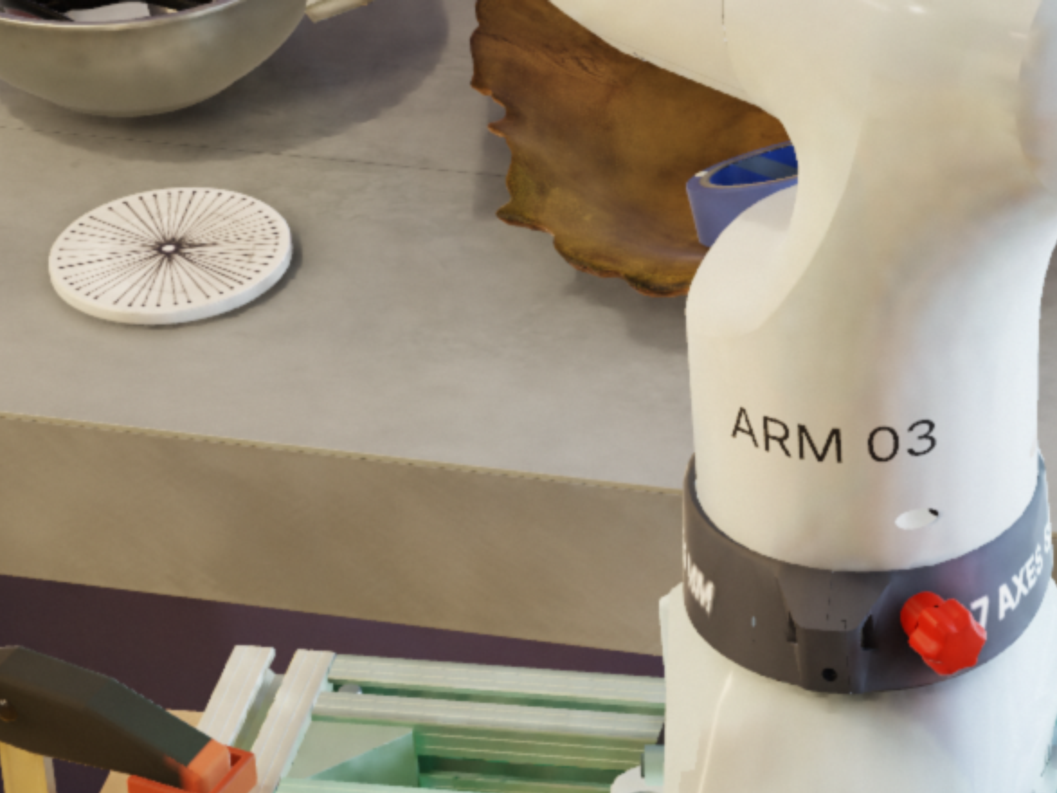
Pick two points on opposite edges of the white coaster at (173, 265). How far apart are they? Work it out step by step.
Physical size ≈ 10.5 cm
Opposite edges: (48, 255), (291, 255)
Apparent size = 291 - 48 = 243 px
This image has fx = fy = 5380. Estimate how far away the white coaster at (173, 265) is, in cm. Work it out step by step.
Depth = focal length * physical size / apparent size = 5380 * 10.5 / 243 = 232.5 cm
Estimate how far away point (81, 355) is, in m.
2.241
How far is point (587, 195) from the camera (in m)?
2.265
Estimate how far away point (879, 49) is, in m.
1.572
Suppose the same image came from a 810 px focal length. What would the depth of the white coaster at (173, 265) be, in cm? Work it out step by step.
Depth = focal length * physical size / apparent size = 810 * 10.5 / 243 = 35.0 cm
